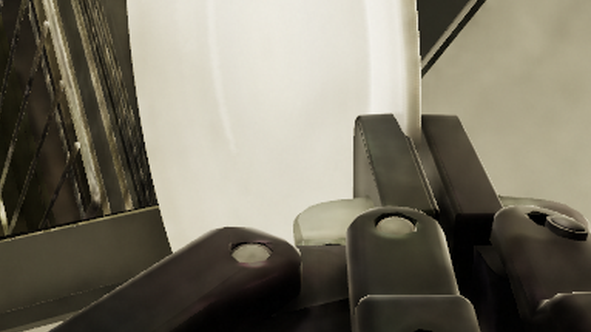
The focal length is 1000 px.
Guess how far the surface at (318,320) is from the lens. No need to be exact.

12 centimeters.

Find which of the surface at (528,91) and the surface at (412,297) lies farther from the camera.

The surface at (528,91).

Can you tell how far the surface at (543,247) is from the camera? No need to be exact.

12 centimeters.

Compute the depth of the surface at (298,116) in camera coordinates. No need to be exact.

22 centimeters.

What's the 3D distance the surface at (412,297) to the surface at (516,320)? No need to be exact.

3 centimeters.

